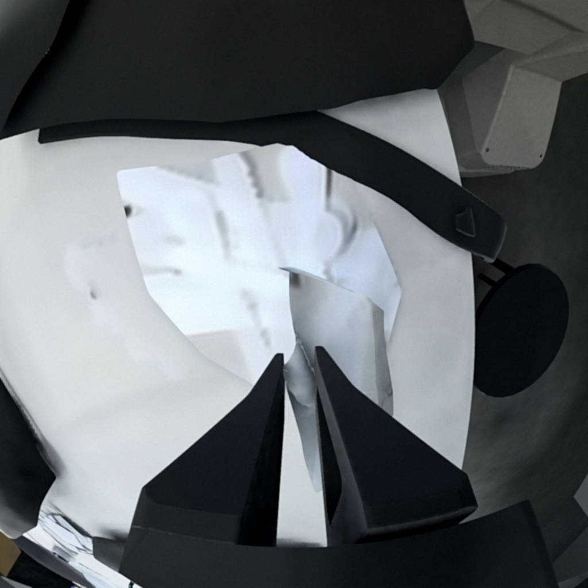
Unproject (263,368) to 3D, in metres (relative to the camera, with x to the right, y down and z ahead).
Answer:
(-0.023, 0.056, 0.217)

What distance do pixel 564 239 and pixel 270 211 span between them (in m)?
1.40

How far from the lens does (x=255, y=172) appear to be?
18.3 centimetres

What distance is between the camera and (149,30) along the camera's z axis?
10.9 cm

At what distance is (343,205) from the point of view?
187mm

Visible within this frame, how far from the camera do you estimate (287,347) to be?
212mm

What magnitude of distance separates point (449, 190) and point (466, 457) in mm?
1632

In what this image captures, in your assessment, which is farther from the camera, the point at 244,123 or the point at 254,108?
the point at 244,123

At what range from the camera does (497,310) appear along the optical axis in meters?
0.48

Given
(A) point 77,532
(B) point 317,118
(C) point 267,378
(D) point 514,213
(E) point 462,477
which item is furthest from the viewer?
(D) point 514,213

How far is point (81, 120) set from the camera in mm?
139

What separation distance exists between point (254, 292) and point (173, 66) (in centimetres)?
15.8

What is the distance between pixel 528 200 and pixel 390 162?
112.5 cm

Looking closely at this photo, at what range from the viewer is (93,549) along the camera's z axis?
1.037ft

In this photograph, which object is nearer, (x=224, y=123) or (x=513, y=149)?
(x=224, y=123)

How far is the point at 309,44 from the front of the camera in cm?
12.7

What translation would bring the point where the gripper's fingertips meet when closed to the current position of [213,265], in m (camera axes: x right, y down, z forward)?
(-0.057, -0.045, 0.085)

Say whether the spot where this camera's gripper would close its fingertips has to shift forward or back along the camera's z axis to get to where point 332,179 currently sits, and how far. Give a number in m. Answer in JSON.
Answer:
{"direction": "forward", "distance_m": 0.071}

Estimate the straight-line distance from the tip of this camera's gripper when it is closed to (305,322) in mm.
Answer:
15

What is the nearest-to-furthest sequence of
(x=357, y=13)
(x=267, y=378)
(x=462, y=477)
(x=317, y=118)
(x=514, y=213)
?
(x=462, y=477) → (x=267, y=378) → (x=357, y=13) → (x=317, y=118) → (x=514, y=213)

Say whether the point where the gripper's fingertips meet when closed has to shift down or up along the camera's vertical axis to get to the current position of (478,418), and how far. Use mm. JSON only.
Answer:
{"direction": "down", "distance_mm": 574}

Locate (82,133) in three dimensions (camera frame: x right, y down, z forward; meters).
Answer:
(-0.167, -0.127, 0.166)

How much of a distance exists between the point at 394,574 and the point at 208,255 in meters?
0.20

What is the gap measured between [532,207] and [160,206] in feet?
4.16

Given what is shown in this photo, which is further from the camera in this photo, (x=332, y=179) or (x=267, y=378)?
(x=332, y=179)

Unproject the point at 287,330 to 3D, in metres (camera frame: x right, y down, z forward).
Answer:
(-0.004, 0.026, 0.208)

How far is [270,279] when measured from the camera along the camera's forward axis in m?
0.20
